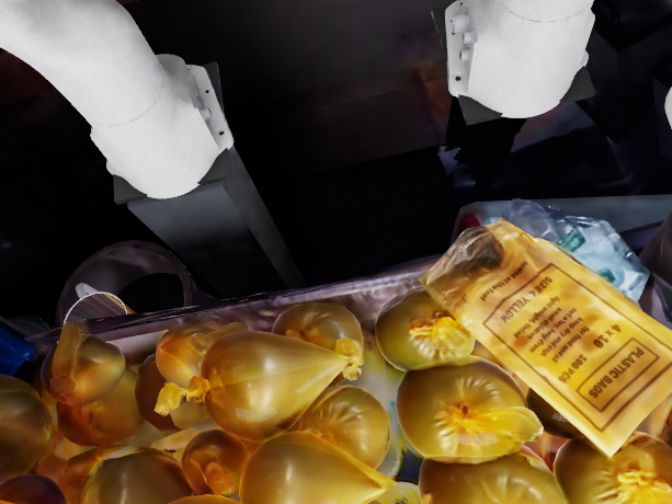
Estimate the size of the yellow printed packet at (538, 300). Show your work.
True size ≈ 26.1 cm
Edge pixels: (461, 233), (657, 405)
Apparent size = sqrt((657 - 461)^2 + (405 - 233)^2) = 261 px
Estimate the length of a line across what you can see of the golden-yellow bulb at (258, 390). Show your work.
True size ≈ 11.8 cm
Edge pixels: (254, 442), (263, 332)
Apparent size = sqrt((263 - 254)^2 + (442 - 332)^2) = 110 px
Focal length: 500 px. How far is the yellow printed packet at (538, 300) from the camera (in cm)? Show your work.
Distance = focal length * true size / apparent size = 500 * 26.1 / 261 = 50.0 cm
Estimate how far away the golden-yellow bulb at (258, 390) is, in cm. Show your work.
Distance = focal length * true size / apparent size = 500 * 11.8 / 110 = 53.6 cm
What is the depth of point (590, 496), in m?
0.51
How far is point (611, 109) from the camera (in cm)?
130.1
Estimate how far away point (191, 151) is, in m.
0.66
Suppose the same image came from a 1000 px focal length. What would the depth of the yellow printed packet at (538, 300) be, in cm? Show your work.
Distance = focal length * true size / apparent size = 1000 * 26.1 / 261 = 100.0 cm
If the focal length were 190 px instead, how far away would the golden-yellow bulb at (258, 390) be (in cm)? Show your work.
Distance = focal length * true size / apparent size = 190 * 11.8 / 110 = 20.4 cm
